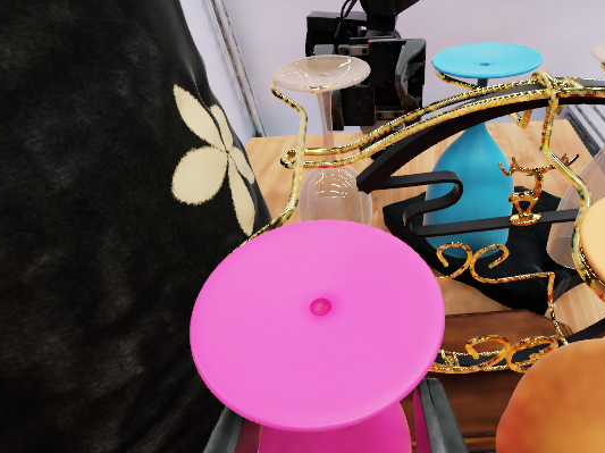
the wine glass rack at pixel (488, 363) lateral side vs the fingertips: Right.
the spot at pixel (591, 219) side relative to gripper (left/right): Right.
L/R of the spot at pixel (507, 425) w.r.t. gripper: Right.
